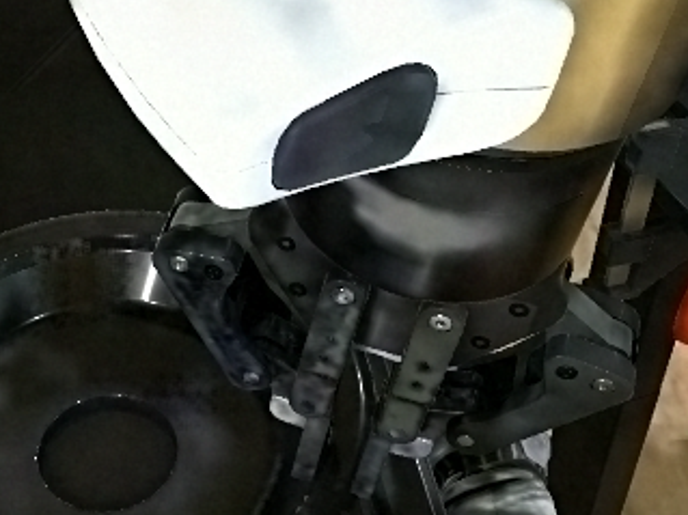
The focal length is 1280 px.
Please tell me the depth of the point at 458,335 as seen from the camera. Give it in cm.
33.0
Tell me the distance from the camera to the point at 391,184. Give it in cm.
27.3
Tell me which of the point at 458,119 and the point at 149,190 is more distant from the lens.
point at 149,190
Where along the depth axis is the point at 320,136, counting from the camera, in cm?
22.2
How far is the point at 33,429 from where the picture was taken, in cm?
45.2
how far away is the point at 557,289 from the camera in this shot
Give it in cm.
32.3
